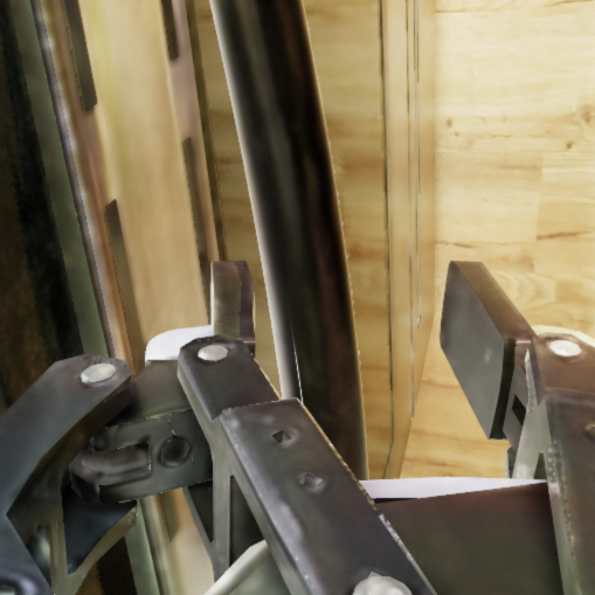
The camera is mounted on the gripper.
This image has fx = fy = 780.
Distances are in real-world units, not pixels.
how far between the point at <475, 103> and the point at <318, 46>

643 millimeters

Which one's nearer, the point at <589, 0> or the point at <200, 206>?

the point at <200, 206>

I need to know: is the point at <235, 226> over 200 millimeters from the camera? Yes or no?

yes

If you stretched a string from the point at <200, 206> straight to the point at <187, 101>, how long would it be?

38 millimeters

